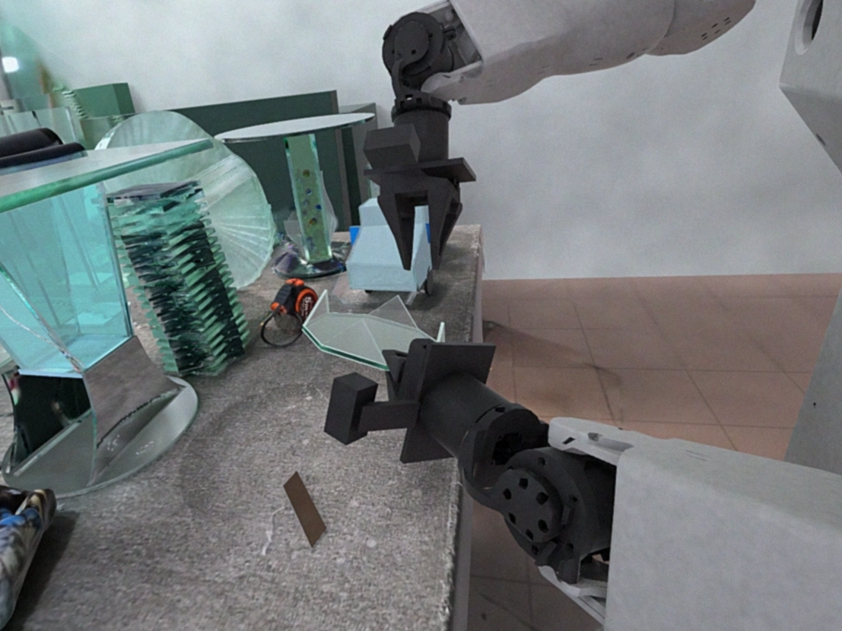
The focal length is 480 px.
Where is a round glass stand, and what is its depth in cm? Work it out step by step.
Position in the image: (319, 227)
Opposite edges: (293, 119), (315, 278)
Size in the image = sqrt((315 - 293)**2 + (278 - 119)**2) = 161 px
Physical size ~ 29.2 cm
Distance = focal length * physical size / size in the image = 480 * 29.2 / 161 = 87.1 cm
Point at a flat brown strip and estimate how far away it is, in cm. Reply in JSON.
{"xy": [295, 485], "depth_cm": 43.8}
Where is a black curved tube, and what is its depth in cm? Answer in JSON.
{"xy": [39, 152], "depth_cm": 44.7}
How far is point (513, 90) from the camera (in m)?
0.545
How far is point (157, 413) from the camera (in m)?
0.557
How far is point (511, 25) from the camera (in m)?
0.481
